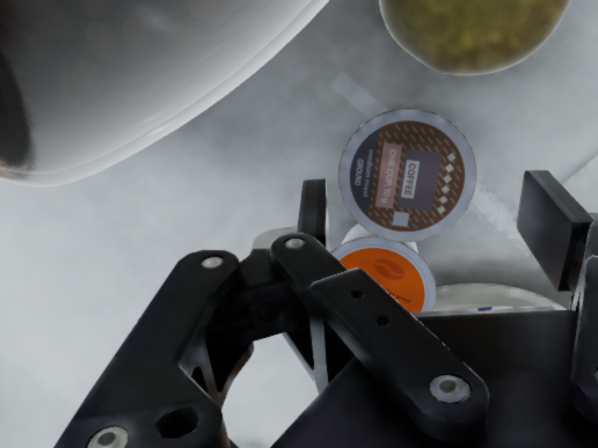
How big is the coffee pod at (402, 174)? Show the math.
Real size: about 5.0 cm
Endpoints: (338, 174), (476, 174)
Size in pixels = 476 - 338 = 138 px
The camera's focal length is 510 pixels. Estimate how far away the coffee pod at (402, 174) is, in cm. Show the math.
Depth = focal length * real size / size in pixels = 510 * 5.0 / 138 = 18.5 cm
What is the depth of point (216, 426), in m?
0.076
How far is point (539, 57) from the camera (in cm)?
21.0
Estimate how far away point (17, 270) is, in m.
0.270
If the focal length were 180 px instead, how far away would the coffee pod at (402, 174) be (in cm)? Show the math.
Depth = focal length * real size / size in pixels = 180 * 5.0 / 138 = 6.5 cm
